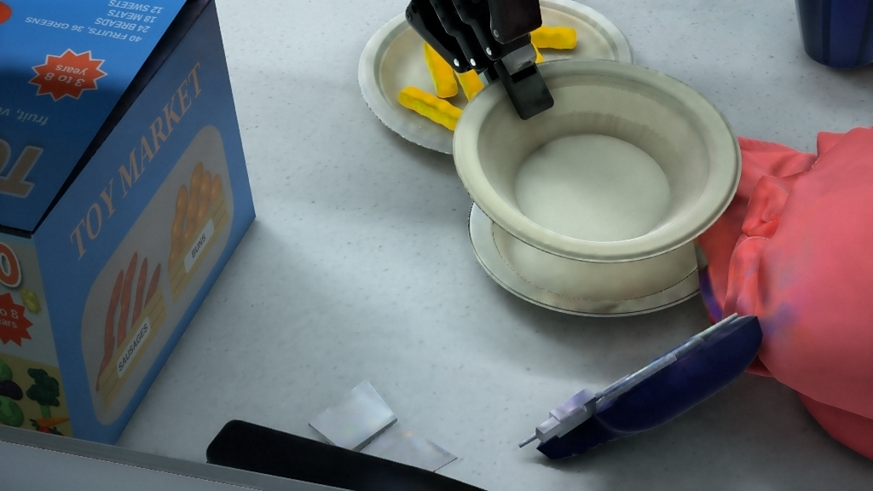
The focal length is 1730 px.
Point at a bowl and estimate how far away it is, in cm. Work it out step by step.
Pixel: (613, 176)
Endpoints: (454, 160), (741, 160)
Size in the image = 741 - 454 = 287 px
Actual size ≈ 15.9 cm
Distance = focal length * actual size / size in the image = 1730 * 15.9 / 287 = 95.8 cm
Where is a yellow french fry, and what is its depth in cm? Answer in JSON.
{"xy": [412, 101], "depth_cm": 110.4}
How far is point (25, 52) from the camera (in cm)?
88.7
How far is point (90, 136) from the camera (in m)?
0.84
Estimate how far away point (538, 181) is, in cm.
99.6
